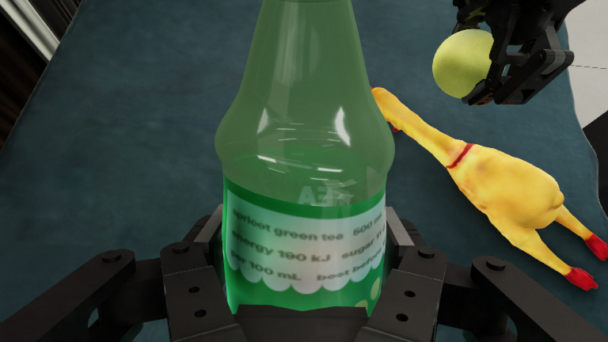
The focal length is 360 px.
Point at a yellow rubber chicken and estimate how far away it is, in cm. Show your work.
Position in the image: (501, 183)
Endpoints: (471, 201), (513, 156)
Size in pixels = sqrt((513 - 471)^2 + (201 - 156)^2) = 62 px
Physical size: about 6.6 cm
Distance = focal length * physical size / size in pixels = 360 * 6.6 / 62 = 38.3 cm
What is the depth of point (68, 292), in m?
0.09
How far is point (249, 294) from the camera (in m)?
0.12
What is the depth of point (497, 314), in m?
0.10
